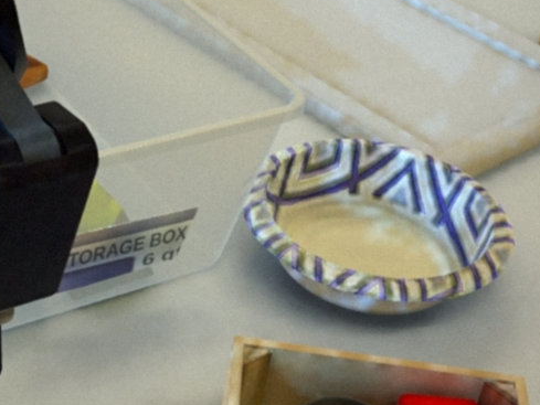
Estimate the distance between the camera and pixel <298, 348>. Use centimetres. Roughly is fine. Leave out the unit. 60
Out of pixel <59, 180> and pixel <202, 280>, which is closer in? pixel <59, 180>
Give me the depth of the blue patterned bowl near <411, 254>. Use centimetres. Roughly is fine. Leave out the unit. 77
